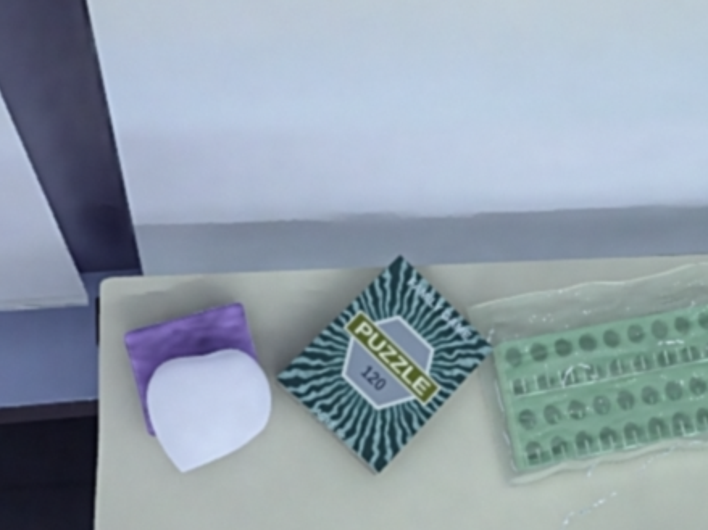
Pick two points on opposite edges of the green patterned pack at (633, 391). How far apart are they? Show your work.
Actual size ≈ 17.5 cm
Edge pixels: (612, 282), (646, 452)
Size in pixels = sqrt((646 - 612)^2 + (452 - 282)^2) = 173 px
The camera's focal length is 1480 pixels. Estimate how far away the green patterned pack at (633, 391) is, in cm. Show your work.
Depth = focal length * actual size / size in pixels = 1480 * 17.5 / 173 = 149.7 cm
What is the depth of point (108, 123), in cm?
133.3
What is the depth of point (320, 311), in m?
1.512
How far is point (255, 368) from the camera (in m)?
1.414
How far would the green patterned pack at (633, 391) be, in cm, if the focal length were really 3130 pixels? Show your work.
Depth = focal length * actual size / size in pixels = 3130 * 17.5 / 173 = 316.6 cm
